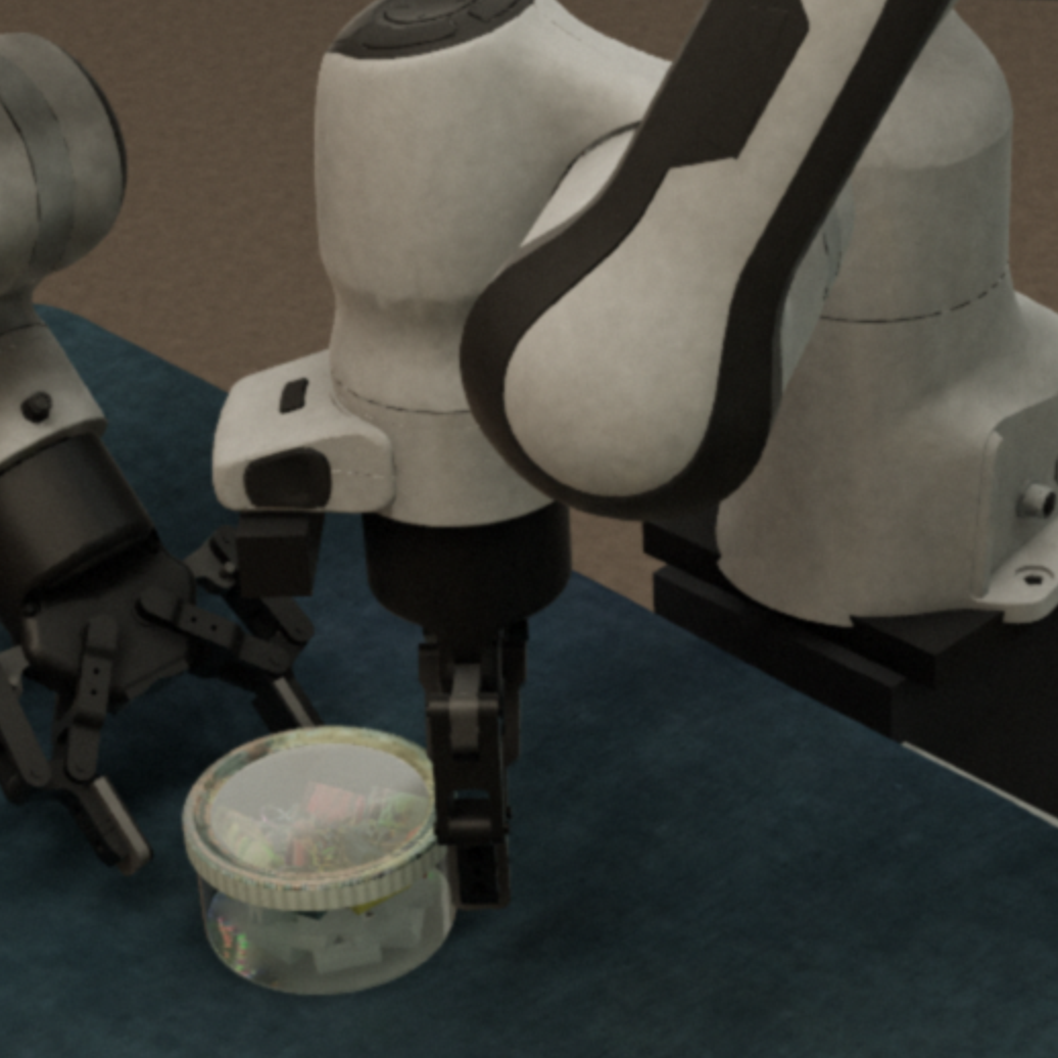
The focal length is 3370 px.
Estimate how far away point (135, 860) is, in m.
1.326
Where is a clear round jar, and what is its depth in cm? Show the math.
Position in the image: (360, 958)
Endpoints: (208, 939), (455, 919)
Size in pixels = √((455 - 208)² + (939 - 919)²) = 248 px
True size ≈ 9.6 cm
Distance from the camera = focal length × true size / size in pixels = 3370 × 9.6 / 248 = 130.5 cm
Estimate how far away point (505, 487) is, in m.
1.162
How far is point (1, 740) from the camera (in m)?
1.320
